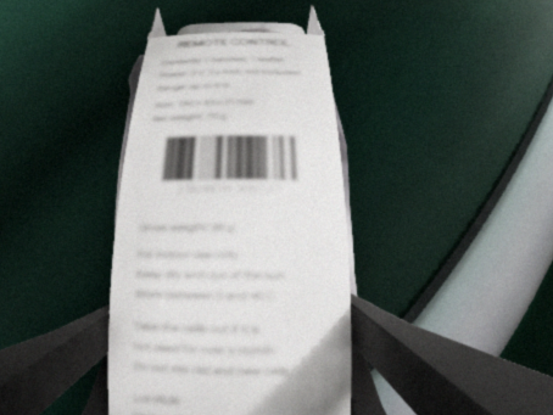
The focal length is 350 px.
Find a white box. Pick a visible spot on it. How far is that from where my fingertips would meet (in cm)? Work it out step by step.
Where the fingertips would meet: pixel (232, 313), depth ≈ 10.4 cm
White box: pixel (227, 219), depth ≈ 8.8 cm
Ahead = object depth − fingertip depth = 8.8 − 10.4 = -1.6 cm
Right of the fingertips ≈ 0.0 cm
Down from the fingertips ≈ -2.7 cm
Total distance = √(ahead² + right² + down²) = √((-1.6)² + 0.0² + (-2.7)²) = 3.1 cm
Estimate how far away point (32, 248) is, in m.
0.139
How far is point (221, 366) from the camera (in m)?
0.080
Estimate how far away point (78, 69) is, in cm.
15.9
